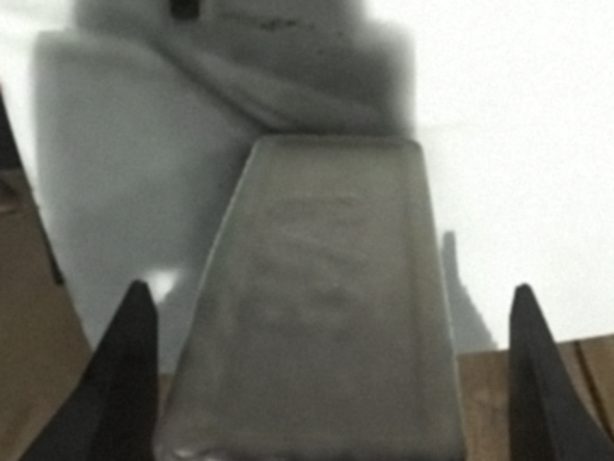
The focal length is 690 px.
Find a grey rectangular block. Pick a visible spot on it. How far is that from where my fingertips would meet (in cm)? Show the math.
Where the fingertips would meet: at (329, 303), depth ≈ 13.6 cm
Grey rectangular block: at (298, 424), depth ≈ 10.2 cm
Forward = object depth − fingertip depth = 10.2 − 13.6 = -3.4 cm
Right of the fingertips ≈ -0.3 cm
Down from the fingertips ≈ 1.2 cm
Total distance = √(forward² + right² + down²) = √((-3.4)² + (-0.3)² + 1.2²) = 3.6 cm
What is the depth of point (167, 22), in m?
0.195
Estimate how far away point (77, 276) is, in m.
0.231
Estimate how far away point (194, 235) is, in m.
0.223
